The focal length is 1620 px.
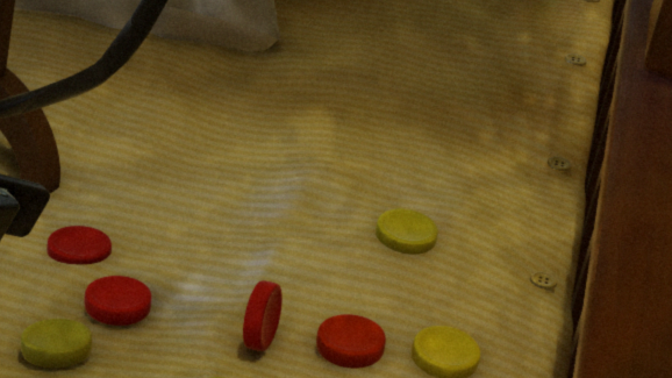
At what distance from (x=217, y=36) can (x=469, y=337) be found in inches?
12.75

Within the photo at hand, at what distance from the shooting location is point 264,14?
100.8 cm

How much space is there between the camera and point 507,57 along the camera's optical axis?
3.350 ft

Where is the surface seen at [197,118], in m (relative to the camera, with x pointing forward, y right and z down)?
(0.929, -0.080, -0.041)

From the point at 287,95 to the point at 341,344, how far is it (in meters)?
0.256

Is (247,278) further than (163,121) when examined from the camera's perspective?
No

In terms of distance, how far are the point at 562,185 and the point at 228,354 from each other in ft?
0.848

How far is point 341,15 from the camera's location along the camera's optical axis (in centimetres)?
106.5

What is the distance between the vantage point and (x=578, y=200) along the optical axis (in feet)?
2.950

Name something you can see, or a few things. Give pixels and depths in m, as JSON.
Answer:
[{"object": "red circle", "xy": [344, 343], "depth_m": 0.744}, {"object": "yellow circle", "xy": [51, 333], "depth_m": 0.743}]

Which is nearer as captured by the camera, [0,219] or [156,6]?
[156,6]

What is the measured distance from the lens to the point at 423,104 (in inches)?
37.69

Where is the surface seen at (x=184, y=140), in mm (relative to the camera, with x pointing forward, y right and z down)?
(910, -85, -27)

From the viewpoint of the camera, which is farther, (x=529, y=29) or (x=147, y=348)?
(x=529, y=29)

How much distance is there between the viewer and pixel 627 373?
0.595 metres

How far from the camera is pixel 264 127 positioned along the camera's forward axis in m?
0.929

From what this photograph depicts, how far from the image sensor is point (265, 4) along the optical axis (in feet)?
3.322

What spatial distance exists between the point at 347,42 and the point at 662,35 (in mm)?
269
